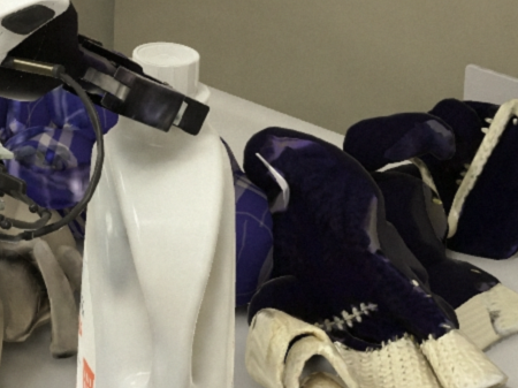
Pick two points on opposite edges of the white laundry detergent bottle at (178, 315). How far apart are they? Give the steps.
Real size ≈ 10.7 cm
Opposite edges: (79, 312), (234, 317)
Size in the image = sqrt((234 - 79)^2 + (317 - 312)^2) = 155 px
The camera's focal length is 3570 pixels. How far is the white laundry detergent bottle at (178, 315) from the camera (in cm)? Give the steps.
Depth = focal length * real size / size in the image = 3570 * 10.7 / 155 = 246.4 cm
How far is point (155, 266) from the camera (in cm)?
228.3
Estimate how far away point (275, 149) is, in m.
2.652
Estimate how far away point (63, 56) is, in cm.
223.3
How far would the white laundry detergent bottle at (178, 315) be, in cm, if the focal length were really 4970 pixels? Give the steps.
Depth = focal length * real size / size in the image = 4970 * 10.7 / 155 = 343.1 cm
